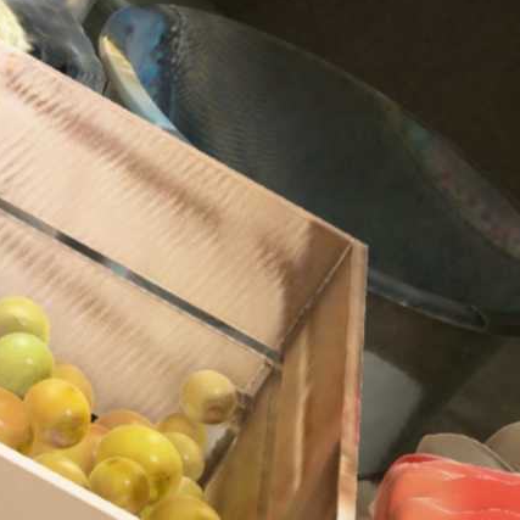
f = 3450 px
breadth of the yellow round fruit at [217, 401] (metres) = 0.03
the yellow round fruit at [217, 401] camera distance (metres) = 2.09
